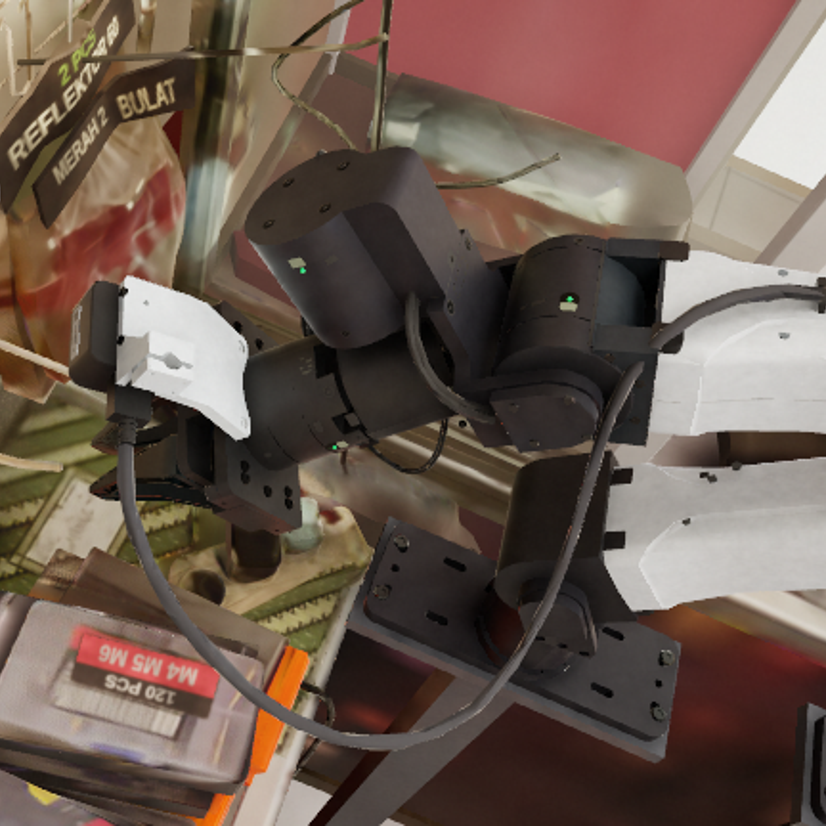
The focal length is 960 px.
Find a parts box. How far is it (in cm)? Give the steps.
Position in the image: (184, 733)
Edges: (1, 669), (256, 722)
Apparent span = √((256 - 1)² + (722 - 669)²) = 260 px
True span ≈ 11.9 cm
Distance from the camera = focal length · true span / apparent span = 960 · 11.9 / 260 = 43.9 cm
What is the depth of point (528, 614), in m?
0.494
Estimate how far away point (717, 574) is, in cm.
46.0
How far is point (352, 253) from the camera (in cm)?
36.5
